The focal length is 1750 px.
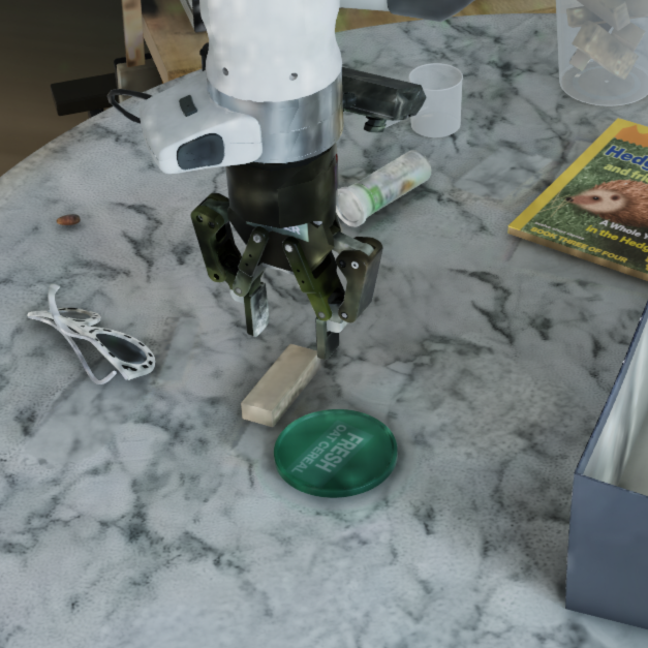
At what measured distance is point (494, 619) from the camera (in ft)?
3.54

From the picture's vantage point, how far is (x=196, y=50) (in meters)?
1.72

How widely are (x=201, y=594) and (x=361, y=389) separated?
22.5cm

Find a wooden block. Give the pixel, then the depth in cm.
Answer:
[283,372], 125.3 cm

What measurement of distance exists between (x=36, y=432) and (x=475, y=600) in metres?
0.34

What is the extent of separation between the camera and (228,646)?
1071 millimetres

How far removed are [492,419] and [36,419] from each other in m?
0.32

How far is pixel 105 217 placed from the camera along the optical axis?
144.8 cm

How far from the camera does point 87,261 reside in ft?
4.59

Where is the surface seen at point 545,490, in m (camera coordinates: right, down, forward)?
(0.148, 0.111, 1.170)

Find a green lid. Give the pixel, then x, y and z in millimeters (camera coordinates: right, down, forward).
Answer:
(316, 444), at (-5, 84, 1207)

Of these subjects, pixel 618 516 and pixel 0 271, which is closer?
pixel 618 516

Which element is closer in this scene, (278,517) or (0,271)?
(278,517)

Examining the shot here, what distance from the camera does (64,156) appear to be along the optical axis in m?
1.53

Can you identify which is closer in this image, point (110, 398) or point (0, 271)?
point (110, 398)

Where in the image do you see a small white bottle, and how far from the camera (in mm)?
[388,179], 1426 mm

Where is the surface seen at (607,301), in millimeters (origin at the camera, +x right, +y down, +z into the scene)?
(215, -17, 1332)

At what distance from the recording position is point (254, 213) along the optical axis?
1153 mm

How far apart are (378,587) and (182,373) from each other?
260mm

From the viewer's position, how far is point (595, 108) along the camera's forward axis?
5.104 feet
